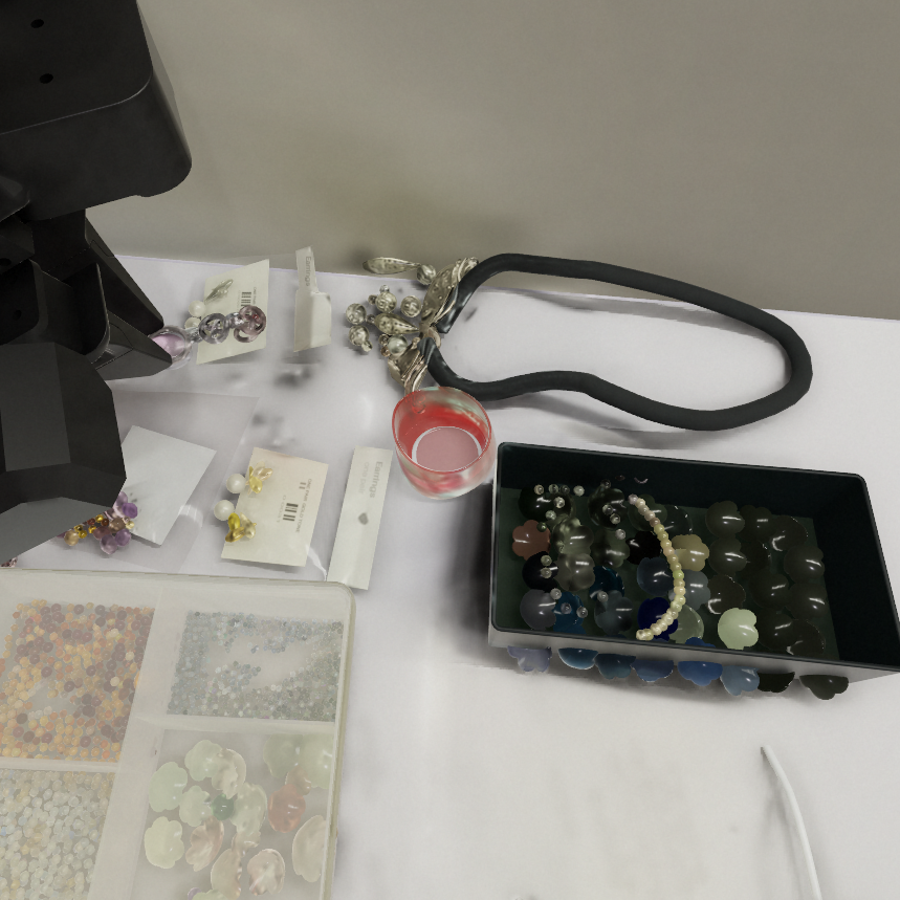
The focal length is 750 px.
[request] Across, is the red clear cup @ (432,476) bigger than 3 centimeters?
1. No
2. Yes
[reply] 2
[request] Find the depth of the red clear cup @ (432,476).
1. 29.7 centimeters
2. 16.0 centimeters
[reply] 1
